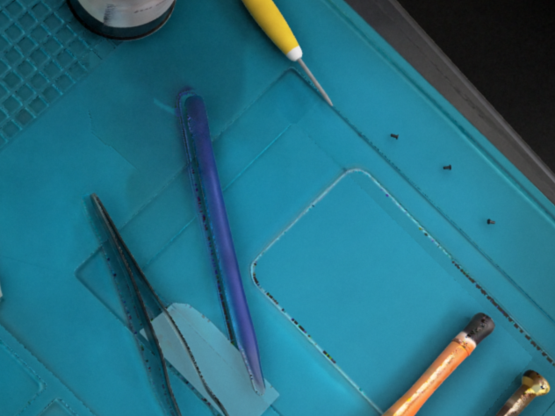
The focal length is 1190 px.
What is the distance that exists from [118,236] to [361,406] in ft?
0.425

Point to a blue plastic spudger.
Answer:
(212, 190)

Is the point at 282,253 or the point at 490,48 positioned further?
the point at 490,48

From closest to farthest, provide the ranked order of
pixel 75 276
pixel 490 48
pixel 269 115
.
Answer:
pixel 75 276, pixel 269 115, pixel 490 48

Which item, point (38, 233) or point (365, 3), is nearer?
point (38, 233)

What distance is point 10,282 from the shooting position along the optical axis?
50.4 centimetres

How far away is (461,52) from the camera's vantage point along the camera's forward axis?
1.033 meters

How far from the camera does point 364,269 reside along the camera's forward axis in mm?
538

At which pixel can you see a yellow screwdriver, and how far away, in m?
(276, 20), 0.546 m

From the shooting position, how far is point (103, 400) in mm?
500

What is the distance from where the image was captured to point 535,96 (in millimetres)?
1038

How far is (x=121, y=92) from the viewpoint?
0.535 m

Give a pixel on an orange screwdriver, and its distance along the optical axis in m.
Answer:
[462, 350], 0.527 m

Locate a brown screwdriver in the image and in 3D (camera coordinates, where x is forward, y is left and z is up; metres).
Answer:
(532, 383), at (0.528, -0.113, -0.078)

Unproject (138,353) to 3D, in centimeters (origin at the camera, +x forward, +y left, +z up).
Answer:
(50.8, 5.9, -6.2)

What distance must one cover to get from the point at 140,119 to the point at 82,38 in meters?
0.046

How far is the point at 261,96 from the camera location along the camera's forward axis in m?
0.550

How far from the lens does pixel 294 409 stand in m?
0.516

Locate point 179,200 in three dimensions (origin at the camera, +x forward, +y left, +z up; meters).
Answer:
(0.529, 0.044, 0.003)

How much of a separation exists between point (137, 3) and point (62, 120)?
0.065m

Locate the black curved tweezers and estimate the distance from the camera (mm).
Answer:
(108, 225), 508 mm
